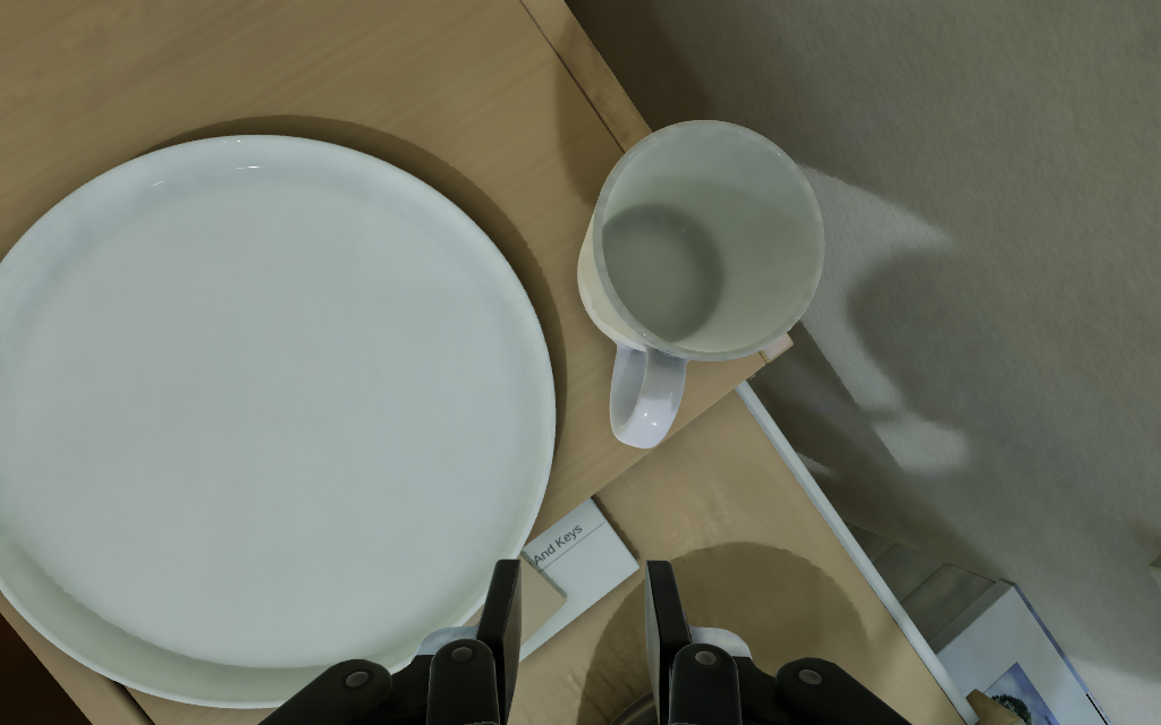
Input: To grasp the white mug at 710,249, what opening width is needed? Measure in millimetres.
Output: Approx. 104 millimetres.
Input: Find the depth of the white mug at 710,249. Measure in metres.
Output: Approx. 0.311 metres.
